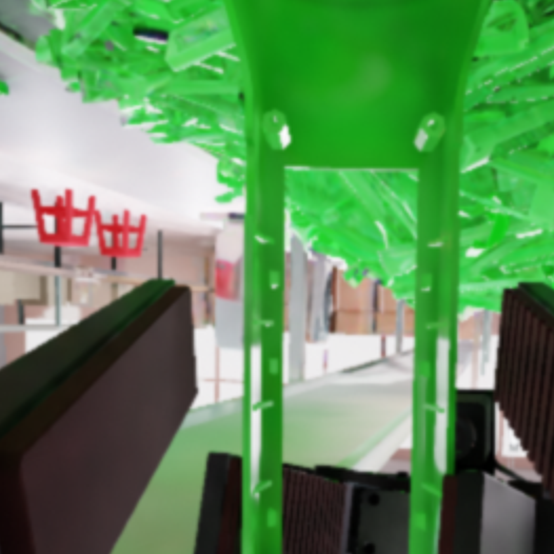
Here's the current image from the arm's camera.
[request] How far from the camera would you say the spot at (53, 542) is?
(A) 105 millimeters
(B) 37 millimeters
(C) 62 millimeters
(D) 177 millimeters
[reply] (C)
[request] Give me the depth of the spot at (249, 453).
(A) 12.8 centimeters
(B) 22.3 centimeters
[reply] (A)
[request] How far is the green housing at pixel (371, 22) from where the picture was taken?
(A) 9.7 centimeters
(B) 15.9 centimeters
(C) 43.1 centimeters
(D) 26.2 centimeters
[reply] (B)
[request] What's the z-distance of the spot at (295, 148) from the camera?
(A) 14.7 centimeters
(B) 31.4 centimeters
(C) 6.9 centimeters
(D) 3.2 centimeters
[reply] (A)
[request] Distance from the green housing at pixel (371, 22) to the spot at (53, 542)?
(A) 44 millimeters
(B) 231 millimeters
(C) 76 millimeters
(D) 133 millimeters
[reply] (D)
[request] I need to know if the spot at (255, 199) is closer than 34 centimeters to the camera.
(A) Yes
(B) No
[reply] (A)
